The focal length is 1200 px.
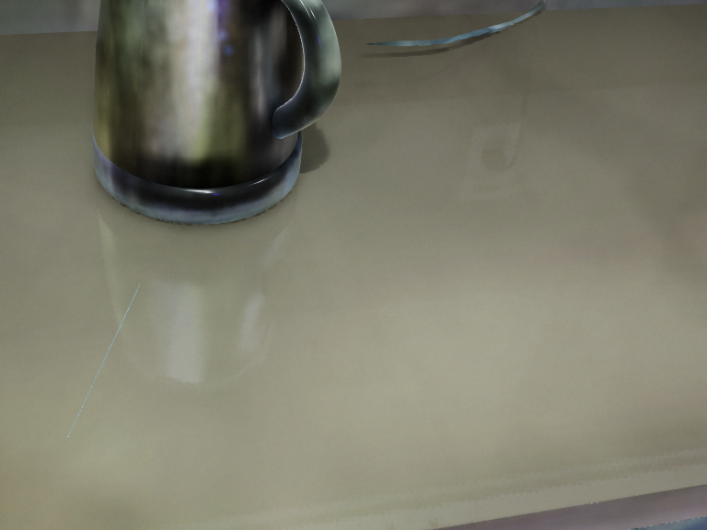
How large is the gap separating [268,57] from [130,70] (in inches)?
4.04

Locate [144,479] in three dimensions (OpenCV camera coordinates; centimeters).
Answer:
(-13.3, 13.7, 76.2)

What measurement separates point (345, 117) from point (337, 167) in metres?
0.08

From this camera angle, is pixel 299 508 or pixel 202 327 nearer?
pixel 299 508

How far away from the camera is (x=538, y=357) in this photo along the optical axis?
0.88 m

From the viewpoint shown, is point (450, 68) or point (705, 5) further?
point (705, 5)

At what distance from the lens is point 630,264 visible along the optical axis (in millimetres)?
978

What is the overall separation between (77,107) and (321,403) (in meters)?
0.40

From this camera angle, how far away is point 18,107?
1.06 meters

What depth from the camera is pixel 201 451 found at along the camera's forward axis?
2.574 feet

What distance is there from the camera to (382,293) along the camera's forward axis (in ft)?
3.02

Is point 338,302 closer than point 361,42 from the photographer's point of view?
Yes

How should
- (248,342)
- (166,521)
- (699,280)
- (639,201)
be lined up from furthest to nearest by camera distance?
(639,201)
(699,280)
(248,342)
(166,521)

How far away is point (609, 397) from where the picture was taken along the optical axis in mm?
860

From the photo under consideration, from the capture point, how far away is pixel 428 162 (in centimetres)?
105.7

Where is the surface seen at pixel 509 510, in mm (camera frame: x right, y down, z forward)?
(101, 159, 774)

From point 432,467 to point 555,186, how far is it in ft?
1.15

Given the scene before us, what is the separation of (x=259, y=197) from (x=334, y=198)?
0.07m

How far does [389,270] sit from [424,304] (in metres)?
0.04

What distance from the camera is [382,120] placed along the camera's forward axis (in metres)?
1.10

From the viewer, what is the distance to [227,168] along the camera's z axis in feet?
3.05

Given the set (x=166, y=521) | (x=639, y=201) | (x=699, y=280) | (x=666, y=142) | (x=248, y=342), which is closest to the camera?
(x=166, y=521)

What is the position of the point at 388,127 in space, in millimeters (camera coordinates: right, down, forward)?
(32, -126, 1092)
